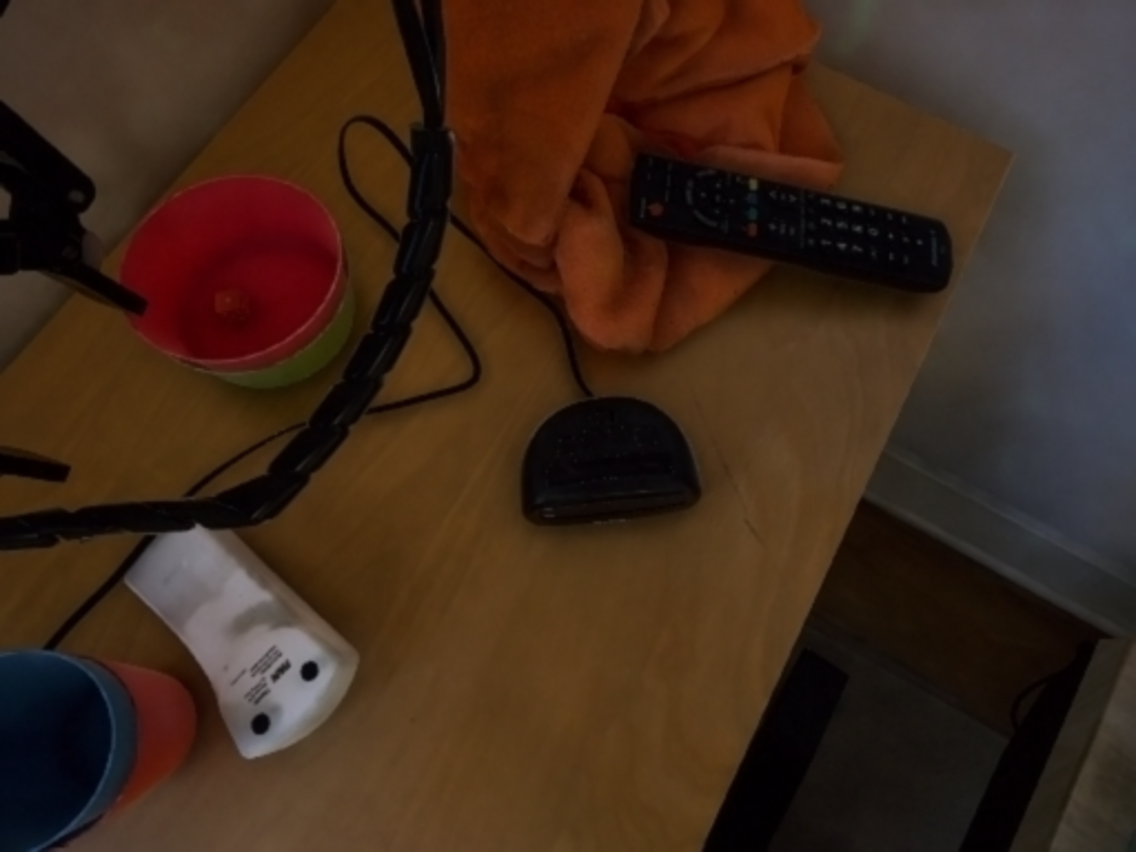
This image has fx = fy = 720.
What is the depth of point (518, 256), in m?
0.435
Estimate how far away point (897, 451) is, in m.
1.057
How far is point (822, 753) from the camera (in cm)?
108.7
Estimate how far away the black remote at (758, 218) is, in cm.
45.7
